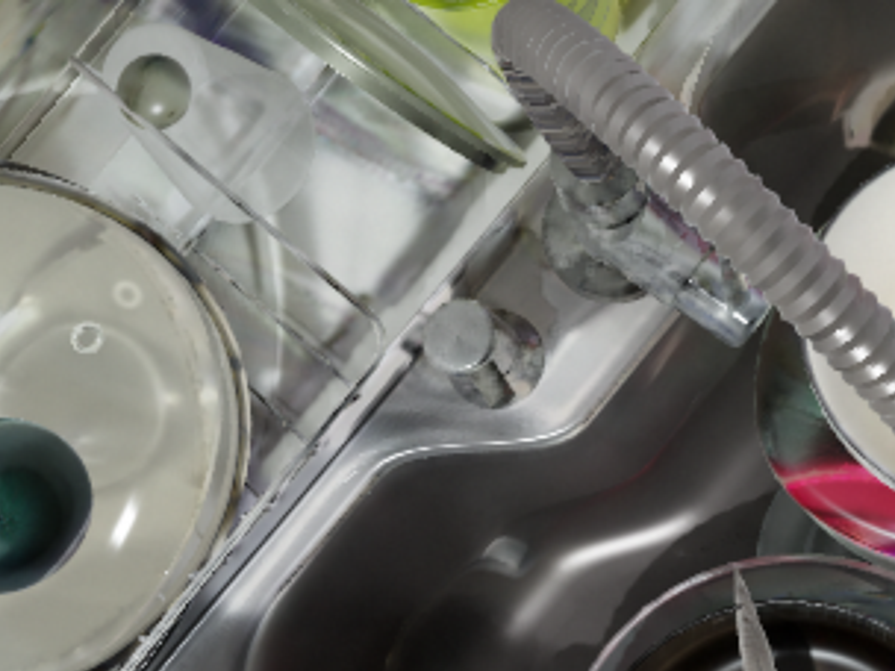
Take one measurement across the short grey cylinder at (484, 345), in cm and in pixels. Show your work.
Physical span ≈ 3.6 cm
Edge pixels: (460, 397), (503, 309)
Apparent span = √((503 - 460)² + (397 - 309)²) = 98 px
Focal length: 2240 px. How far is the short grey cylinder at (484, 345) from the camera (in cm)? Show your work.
Depth = focal length · physical span / apparent span = 2240 · 3.6 / 98 = 82.3 cm
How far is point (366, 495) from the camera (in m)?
0.825
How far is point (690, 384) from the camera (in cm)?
91.2
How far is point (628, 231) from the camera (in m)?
0.715
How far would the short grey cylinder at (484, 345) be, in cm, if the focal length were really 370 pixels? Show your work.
Depth = focal length · physical span / apparent span = 370 · 3.6 / 98 = 13.6 cm
